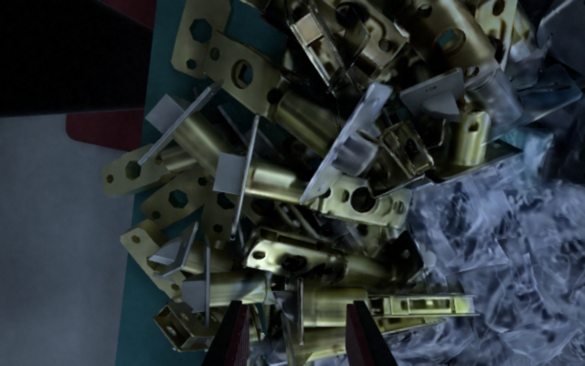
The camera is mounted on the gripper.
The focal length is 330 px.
So which is further, the plastic bag at <536, 326> or pixel <289, 2>?
=> The plastic bag at <536, 326> lies farther out.
Not the pixel distance, the real one: how far is the door latch at <437, 89> from the plastic bag at <536, 326>?
=> About 15.8 cm apart.
what depth is pixel <196, 2> at
=> Close to 18.1 cm.
Work out how far the brass latch at <326, 301> is from the camera's viewpoint.
=> Around 15.7 cm.
What's the range from the camera to pixel <185, 194>?
=> I'd estimate 22.5 cm.
What is the distance between the camera and the door latch at <437, 89>?
=> It's roughly 14.8 cm from the lens.
Does pixel <2, 106> appear closer to the camera than pixel <210, 53> in this picture? (Y/N)
=> N
What's the camera's distance to pixel <236, 9>?
=> It's about 19.7 cm away.
